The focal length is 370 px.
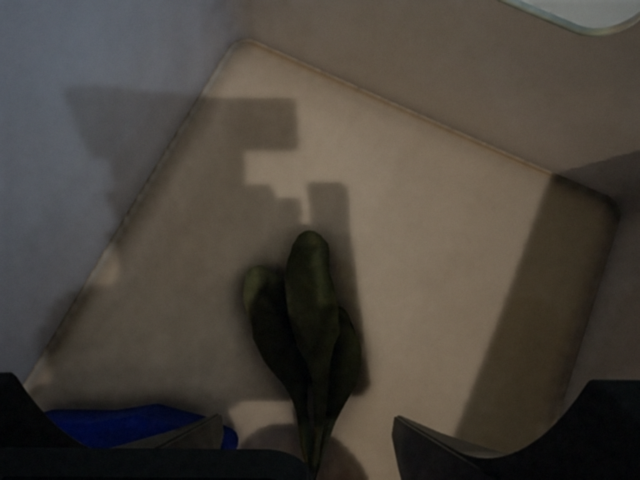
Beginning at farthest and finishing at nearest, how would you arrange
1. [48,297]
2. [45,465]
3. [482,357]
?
[482,357], [48,297], [45,465]

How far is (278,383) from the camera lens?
0.208m

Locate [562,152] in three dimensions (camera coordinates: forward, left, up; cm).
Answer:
(21.5, -14.0, 5.1)

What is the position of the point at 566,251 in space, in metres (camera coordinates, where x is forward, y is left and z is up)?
(0.228, -0.150, -0.007)

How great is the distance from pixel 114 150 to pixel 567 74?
8.67 inches

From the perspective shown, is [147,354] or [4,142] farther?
[147,354]

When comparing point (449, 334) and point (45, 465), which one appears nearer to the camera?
point (45, 465)

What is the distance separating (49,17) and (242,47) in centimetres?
13.6

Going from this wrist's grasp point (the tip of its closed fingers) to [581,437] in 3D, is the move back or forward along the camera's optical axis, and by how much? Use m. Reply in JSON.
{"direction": "back", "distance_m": 0.098}

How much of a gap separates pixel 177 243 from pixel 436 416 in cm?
17.8

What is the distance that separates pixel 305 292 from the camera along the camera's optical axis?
0.641ft

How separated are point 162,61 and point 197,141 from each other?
0.052m

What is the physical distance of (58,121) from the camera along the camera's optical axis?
152mm

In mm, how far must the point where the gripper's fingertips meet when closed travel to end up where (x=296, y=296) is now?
64

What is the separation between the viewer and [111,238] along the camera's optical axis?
0.218 meters

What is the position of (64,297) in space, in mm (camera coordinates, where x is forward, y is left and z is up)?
(202, 138, -31)

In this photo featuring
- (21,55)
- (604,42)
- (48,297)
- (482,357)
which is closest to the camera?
(21,55)

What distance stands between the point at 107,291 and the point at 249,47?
7.06 inches

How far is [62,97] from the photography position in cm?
14.9

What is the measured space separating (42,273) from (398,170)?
0.659 feet

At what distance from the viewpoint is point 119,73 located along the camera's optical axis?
0.561ft

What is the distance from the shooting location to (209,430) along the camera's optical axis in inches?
5.14

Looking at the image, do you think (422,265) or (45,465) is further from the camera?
(422,265)

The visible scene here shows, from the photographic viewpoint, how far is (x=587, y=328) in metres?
0.214

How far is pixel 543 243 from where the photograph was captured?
0.228m

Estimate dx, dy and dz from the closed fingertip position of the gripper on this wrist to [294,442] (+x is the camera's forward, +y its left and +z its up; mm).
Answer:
(52, 9, -36)

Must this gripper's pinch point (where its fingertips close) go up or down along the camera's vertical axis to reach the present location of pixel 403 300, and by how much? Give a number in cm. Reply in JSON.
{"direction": "up", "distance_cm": 3.9}
